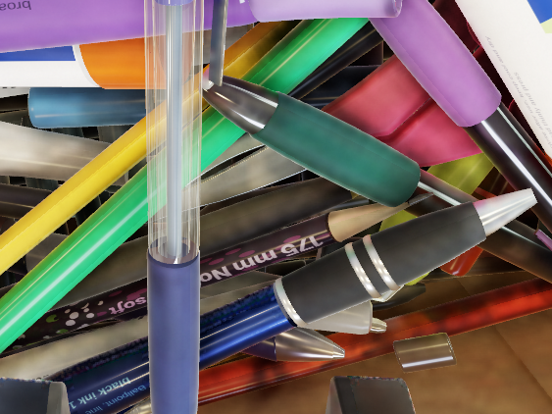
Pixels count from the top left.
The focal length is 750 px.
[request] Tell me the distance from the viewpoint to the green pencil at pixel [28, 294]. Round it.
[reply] 6 in
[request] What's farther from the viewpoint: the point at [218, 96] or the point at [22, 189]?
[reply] the point at [22, 189]
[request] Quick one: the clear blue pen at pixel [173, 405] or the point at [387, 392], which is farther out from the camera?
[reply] the clear blue pen at pixel [173, 405]
